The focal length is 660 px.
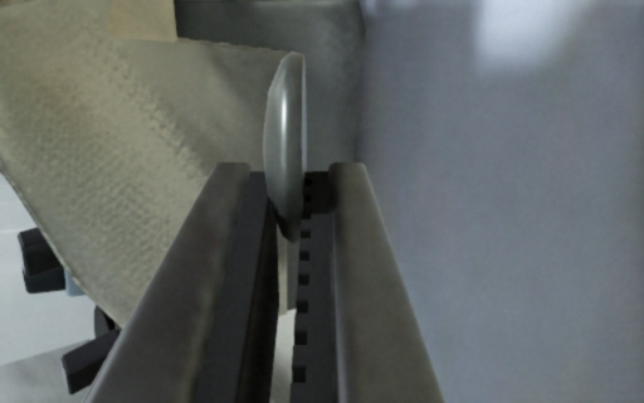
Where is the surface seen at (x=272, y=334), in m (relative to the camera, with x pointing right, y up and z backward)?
(-0.006, -0.015, -0.077)

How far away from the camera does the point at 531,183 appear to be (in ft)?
0.488

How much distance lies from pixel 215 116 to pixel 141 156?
0.074 feet

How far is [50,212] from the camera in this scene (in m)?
0.166

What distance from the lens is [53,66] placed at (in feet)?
0.513

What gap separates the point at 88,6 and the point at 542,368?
13.6cm

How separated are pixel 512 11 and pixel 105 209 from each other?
0.365ft

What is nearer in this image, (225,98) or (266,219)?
(266,219)

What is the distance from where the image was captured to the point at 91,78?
16.2 cm

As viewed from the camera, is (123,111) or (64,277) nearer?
(123,111)

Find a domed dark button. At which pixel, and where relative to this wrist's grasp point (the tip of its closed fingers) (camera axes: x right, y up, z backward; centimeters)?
(291, 92), offset (0.1, 1.7, 1.5)

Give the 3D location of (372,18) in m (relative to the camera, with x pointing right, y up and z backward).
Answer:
(0.015, 0.053, -0.192)

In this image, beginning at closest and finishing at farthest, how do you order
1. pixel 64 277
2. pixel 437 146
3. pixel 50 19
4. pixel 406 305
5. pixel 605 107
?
pixel 406 305 < pixel 605 107 < pixel 50 19 < pixel 437 146 < pixel 64 277

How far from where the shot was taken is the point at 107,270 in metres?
0.178

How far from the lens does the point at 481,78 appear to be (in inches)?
6.20

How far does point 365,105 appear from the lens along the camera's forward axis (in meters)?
0.203

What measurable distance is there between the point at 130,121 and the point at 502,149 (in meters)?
0.093

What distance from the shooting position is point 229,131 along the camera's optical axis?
0.603ft
